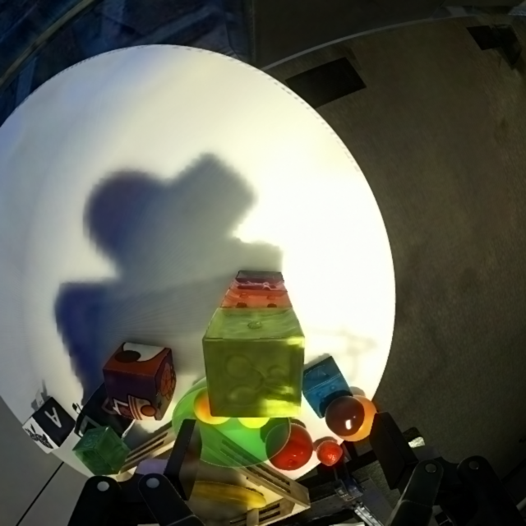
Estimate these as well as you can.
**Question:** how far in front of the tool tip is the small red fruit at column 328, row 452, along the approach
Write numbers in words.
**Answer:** Nineteen centimetres.

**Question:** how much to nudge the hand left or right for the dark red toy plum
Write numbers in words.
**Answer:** Right nine centimetres.

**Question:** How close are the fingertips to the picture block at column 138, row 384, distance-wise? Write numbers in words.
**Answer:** Twenty-three centimetres.

